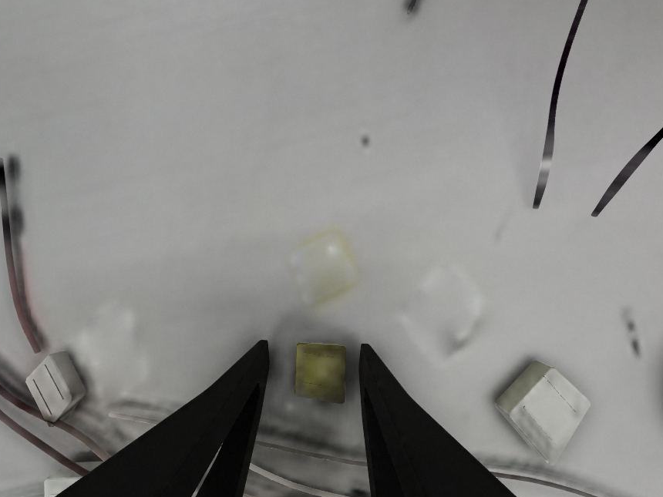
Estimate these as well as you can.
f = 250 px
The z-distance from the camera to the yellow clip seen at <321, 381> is 0.102 metres.
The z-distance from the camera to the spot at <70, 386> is 0.097 metres.
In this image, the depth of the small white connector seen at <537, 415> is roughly 0.096 metres.
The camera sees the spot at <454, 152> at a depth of 0.114 metres.
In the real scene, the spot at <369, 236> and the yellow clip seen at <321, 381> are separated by 0.062 metres, point to point.
